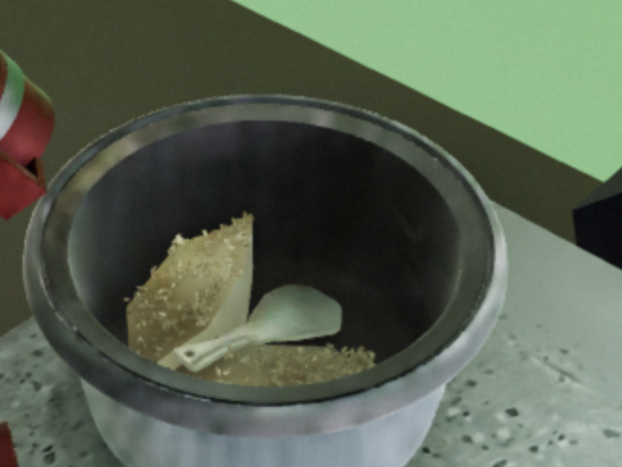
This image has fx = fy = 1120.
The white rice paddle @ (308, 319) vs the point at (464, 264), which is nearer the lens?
The point at (464, 264).
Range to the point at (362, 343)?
~33.1 in.
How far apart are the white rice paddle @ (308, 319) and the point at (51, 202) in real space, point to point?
~8.5 in.
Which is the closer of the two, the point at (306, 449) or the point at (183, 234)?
The point at (306, 449).
